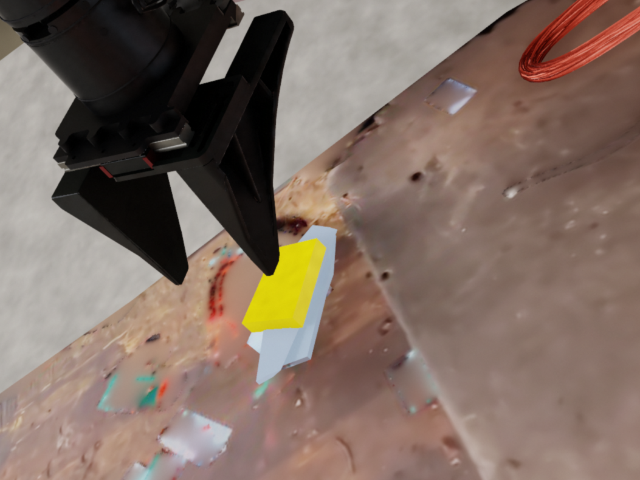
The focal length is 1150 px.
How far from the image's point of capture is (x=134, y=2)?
0.489 m

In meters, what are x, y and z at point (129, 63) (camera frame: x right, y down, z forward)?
(-0.084, -0.078, 0.505)

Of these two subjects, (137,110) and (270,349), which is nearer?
(137,110)

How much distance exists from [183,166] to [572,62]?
0.232 meters

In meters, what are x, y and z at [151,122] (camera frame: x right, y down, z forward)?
(-0.073, -0.051, 0.497)

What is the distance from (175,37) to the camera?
52.3 centimetres

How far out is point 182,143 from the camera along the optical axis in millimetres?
497

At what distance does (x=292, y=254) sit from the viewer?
2.039 feet

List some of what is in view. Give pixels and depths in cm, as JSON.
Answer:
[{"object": "small yellow block", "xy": [290, 285], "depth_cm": 60.4}, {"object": "pale angular scraps", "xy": [264, 341], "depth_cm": 59.9}]

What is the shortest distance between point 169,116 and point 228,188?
0.040 metres

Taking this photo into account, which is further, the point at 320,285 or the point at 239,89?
the point at 320,285

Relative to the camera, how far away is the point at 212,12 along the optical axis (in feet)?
1.747

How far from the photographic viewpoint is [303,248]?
2.029ft

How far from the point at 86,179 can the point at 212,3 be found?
0.103m

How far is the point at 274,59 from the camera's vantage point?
1.790ft

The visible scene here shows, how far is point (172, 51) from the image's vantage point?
518 millimetres

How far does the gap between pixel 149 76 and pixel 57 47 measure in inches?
1.67

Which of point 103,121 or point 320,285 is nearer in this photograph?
point 103,121
